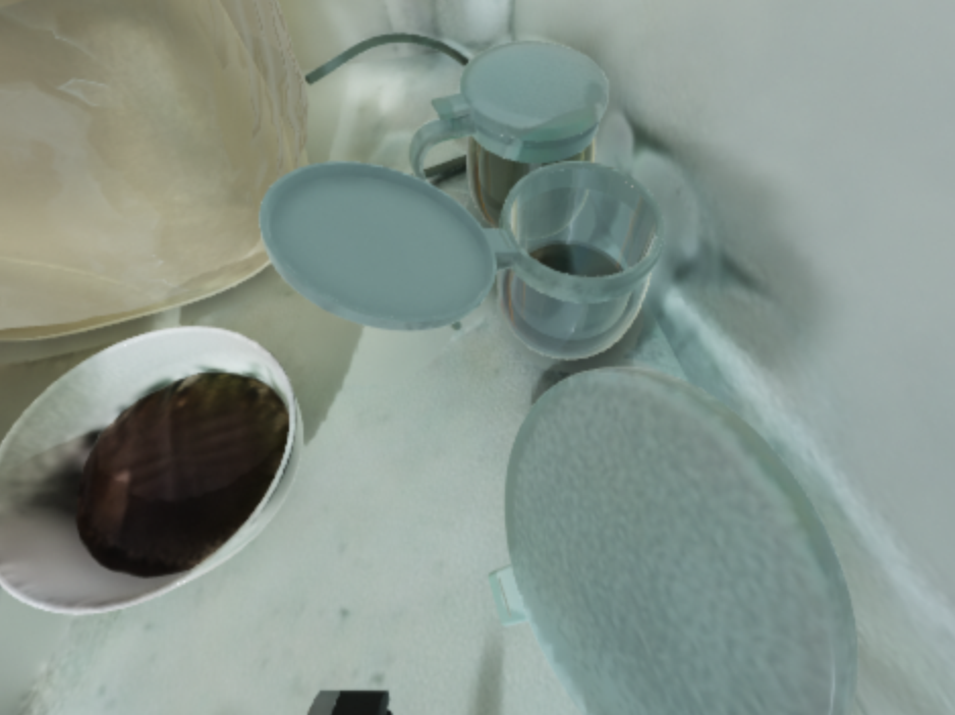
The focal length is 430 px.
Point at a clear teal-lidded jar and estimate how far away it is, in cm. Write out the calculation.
Position in the image: (394, 265)
Edges: (269, 260), (657, 260)
Size in pixels = 657 - 269 = 388 px
Real size: about 15.3 cm
Depth = focal length * real size / size in pixels = 430 * 15.3 / 388 = 17.0 cm
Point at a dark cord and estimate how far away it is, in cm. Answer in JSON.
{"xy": [351, 51], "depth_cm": 35.3}
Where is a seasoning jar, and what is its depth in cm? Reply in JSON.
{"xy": [660, 648], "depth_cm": 8.4}
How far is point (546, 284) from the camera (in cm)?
19.4
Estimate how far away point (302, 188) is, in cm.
16.4
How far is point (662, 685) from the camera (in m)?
0.08
